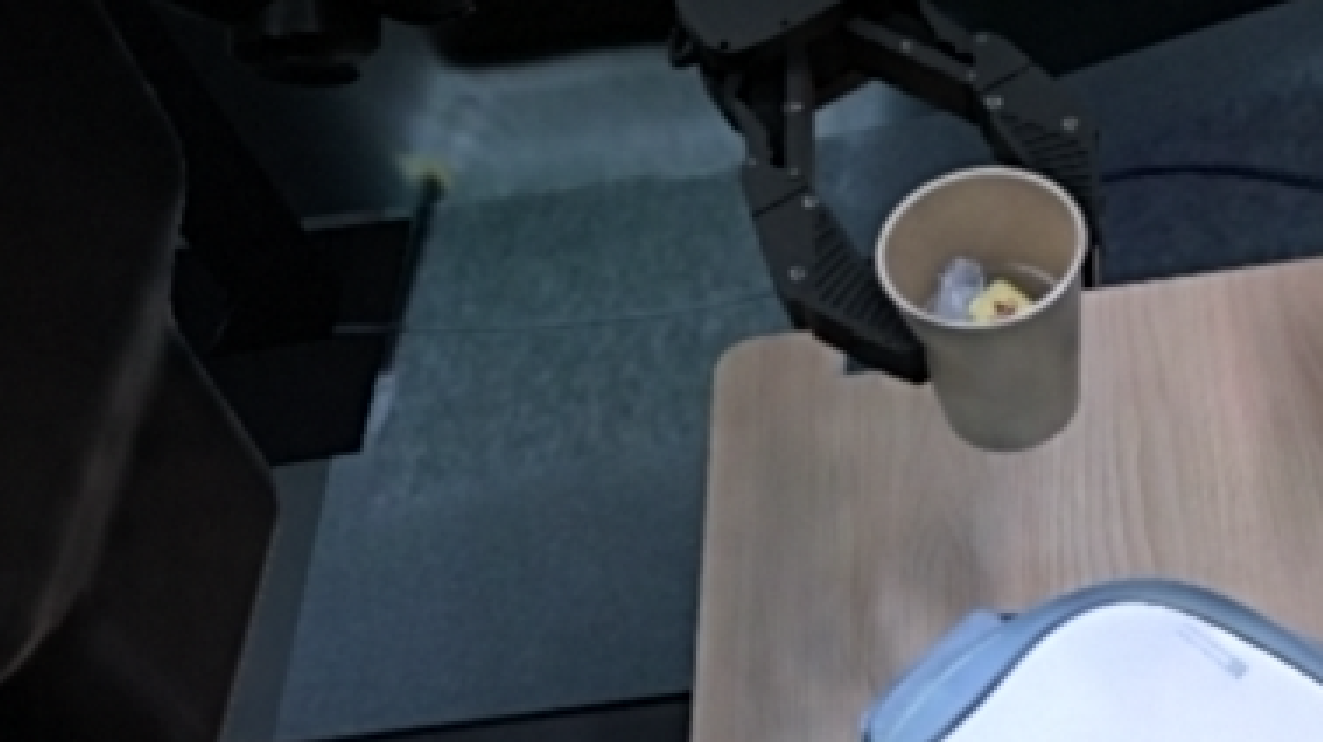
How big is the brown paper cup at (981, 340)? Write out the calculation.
Physical size: about 9.8 cm
Opposite edges: (981, 168), (981, 448)
Apparent size = 448 - 168 = 280 px
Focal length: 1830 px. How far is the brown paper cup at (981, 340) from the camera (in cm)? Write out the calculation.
Distance = focal length * physical size / apparent size = 1830 * 9.8 / 280 = 64.0 cm
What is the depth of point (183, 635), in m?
0.667
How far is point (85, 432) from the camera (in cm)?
57.5
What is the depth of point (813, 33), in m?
0.646
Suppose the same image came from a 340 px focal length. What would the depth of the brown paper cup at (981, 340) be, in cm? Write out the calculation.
Distance = focal length * physical size / apparent size = 340 * 9.8 / 280 = 11.9 cm
